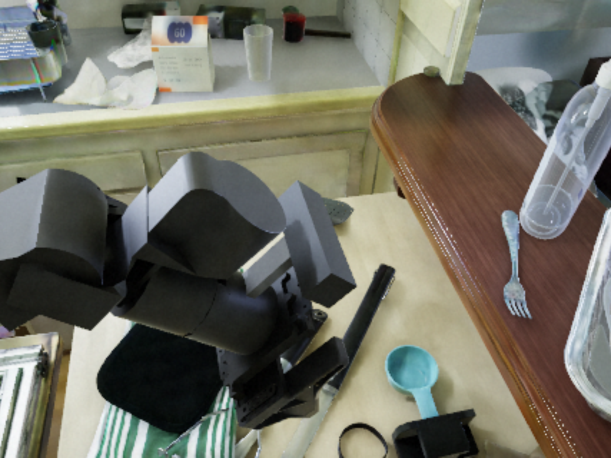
the clear pump bottle located at 590,133 → the crumpled tissue located at 80,90 length: 110.6 centimetres
true distance the surface at 505,338 to the tumbler located at 255,46: 96.0 centimetres
front-most of the crumpled tissue located at 80,90, the clear pump bottle located at 590,133: the clear pump bottle
closest to lens, the surface at 16,188 or the tumbler located at 255,46: the surface at 16,188
range the surface at 83,119 to the surface at 66,262: 102.7 centimetres
farther target (the surface at 505,338, the surface at 66,262): the surface at 505,338
camera range to the surface at 221,244: 29.0 centimetres
